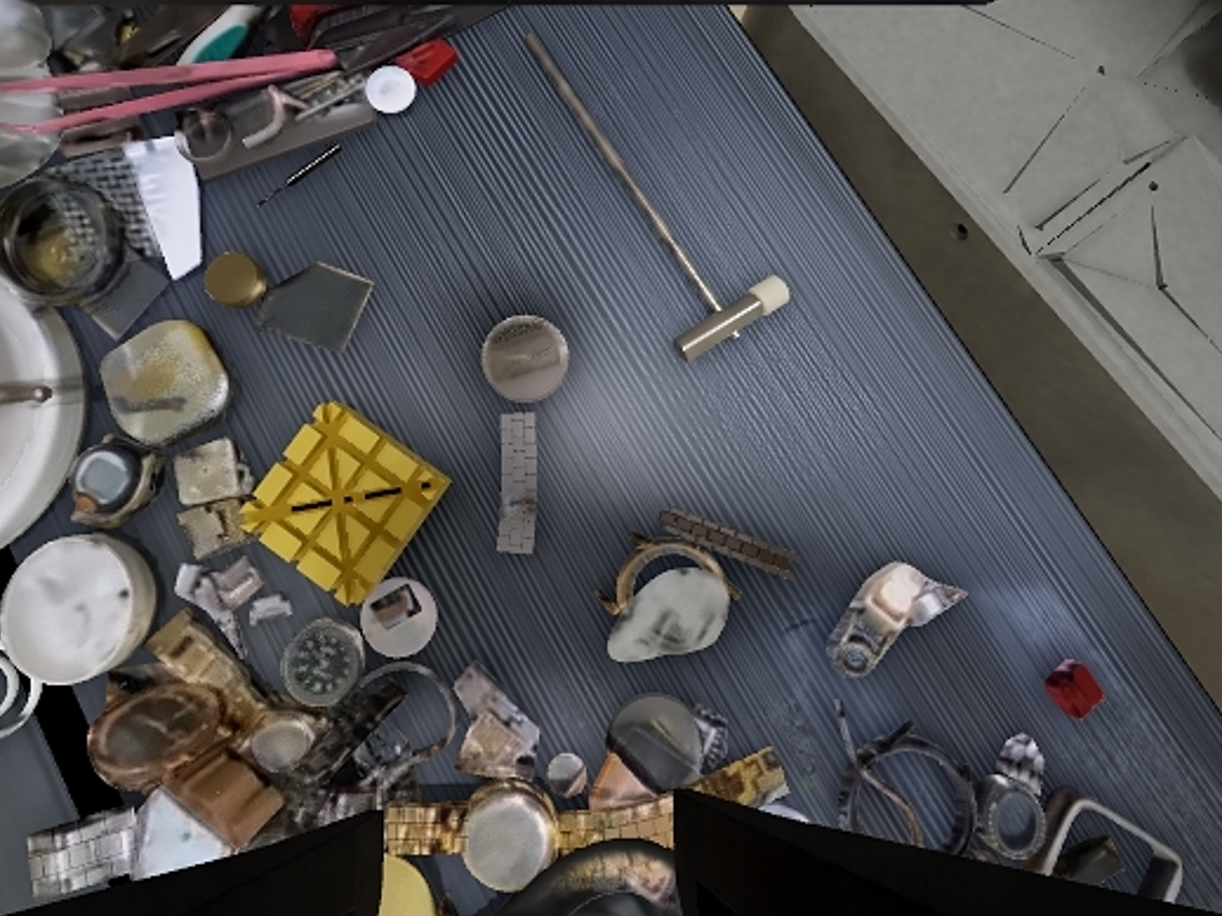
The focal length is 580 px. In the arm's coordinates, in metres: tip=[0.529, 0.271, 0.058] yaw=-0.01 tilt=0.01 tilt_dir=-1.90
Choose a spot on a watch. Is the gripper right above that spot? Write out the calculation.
Watch: pixel (274, 752)
Where the gripper would land: (537, 638)
Offset right in the image ≈ -0.087 m
Offset up in the image ≈ -0.032 m
Image right, in the arm's axes = (cos(yaw), sin(yaw)) = (cos(-0.01), sin(-0.01)) = (1.000, -0.010)
Image up, in the arm's axes = (-sin(yaw), cos(yaw)) = (0.010, 1.000)
Move = offset right * image right + offset up * image up = -0.087 * (1.000, -0.010) + (-0.032) * (0.010, 1.000) = (-0.087, -0.031) m
Goal = tip + move = (0.529, 0.271) + (-0.087, -0.031) = (0.442, 0.240) m
Length of the move = sqrt((-0.087)^2 + (-0.031)^2) = 0.092 m
Lined up (within 0.02 m)? 0.092 >= 0.02, so no
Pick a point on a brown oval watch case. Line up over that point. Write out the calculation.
Brown oval watch case: pixel (144, 733)
Where the gripper would land: (537, 638)
Offset right in the image ≈ -0.123 m
Offset up in the image ≈ -0.021 m
Image right, in the arm's axes = (cos(yaw), sin(yaw)) = (cos(-0.01), sin(-0.01)) = (1.000, -0.010)
Image up, in the arm's axes = (-sin(yaw), cos(yaw)) = (0.010, 1.000)
Move = offset right * image right + offset up * image up = -0.123 * (1.000, -0.010) + (-0.021) * (0.010, 1.000) = (-0.123, -0.020) m
Goal = tip + move = (0.529, 0.271) + (-0.123, -0.020) = (0.406, 0.251) m
Length of the move = sqrt((-0.123)^2 + (-0.020)^2) = 0.125 m
Lined up before the move (within 0.02 m)? 0.125 >= 0.02, so no
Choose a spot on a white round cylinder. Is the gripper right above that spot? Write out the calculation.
White round cylinder: pixel (78, 613)
Where the gripper would land: (537, 638)
Offset right in the image ≈ -0.153 m
Offset up in the image ≈ 0.012 m
Image right, in the arm's axes = (cos(yaw), sin(yaw)) = (cos(-0.01), sin(-0.01)) = (1.000, -0.010)
Image up, in the arm's axes = (-sin(yaw), cos(yaw)) = (0.010, 1.000)
Move = offset right * image right + offset up * image up = -0.153 * (1.000, -0.010) + 0.012 * (0.010, 1.000) = (-0.153, 0.014) m
Goal = tip + move = (0.529, 0.271) + (-0.153, 0.014) = (0.376, 0.285) m
Length of the move = sqrt((-0.153)^2 + 0.014^2) = 0.154 m
Lined up (within 0.02 m)? 0.154 >= 0.02, so no
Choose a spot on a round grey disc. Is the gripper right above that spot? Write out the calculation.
Round grey disc: pixel (535, 349)
Where the gripper would land: (537, 638)
Offset right in the image ≈ -0.001 m
Offset up in the image ≈ 0.103 m
Image right, in the arm's axes = (cos(yaw), sin(yaw)) = (cos(-0.01), sin(-0.01)) = (1.000, -0.010)
Image up, in the arm's axes = (-sin(yaw), cos(yaw)) = (0.010, 1.000)
Move = offset right * image right + offset up * image up = -0.001 * (1.000, -0.010) + 0.103 * (0.010, 1.000) = (0.000, 0.103) m
Goal = tip + move = (0.529, 0.271) + (0.000, 0.103) = (0.529, 0.374) m
Length of the move = sqrt(0.000^2 + 0.103^2) = 0.103 m
Lined up (within 0.02 m)? 0.103 >= 0.02, so no
